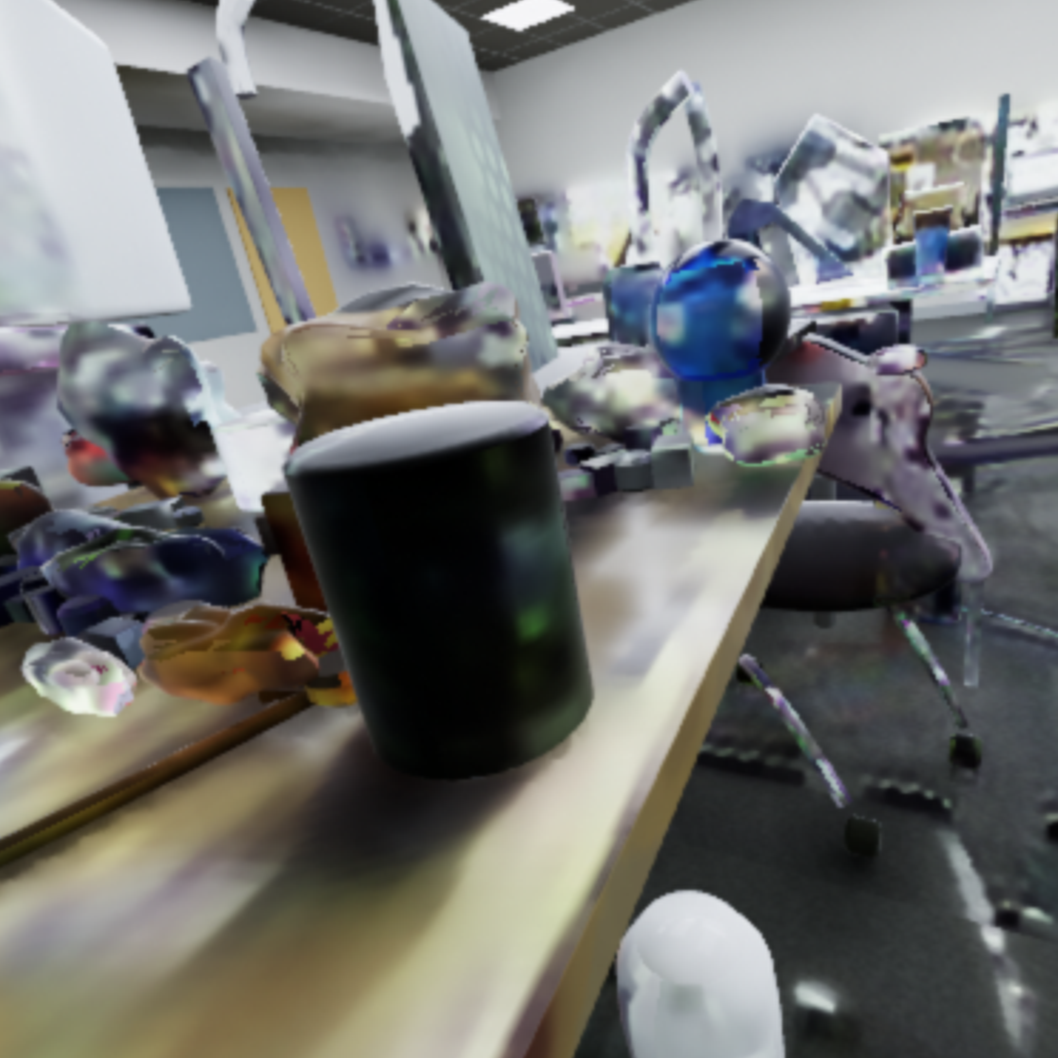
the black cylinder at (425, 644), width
7.0 cm.
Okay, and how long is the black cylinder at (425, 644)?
11.0 cm.
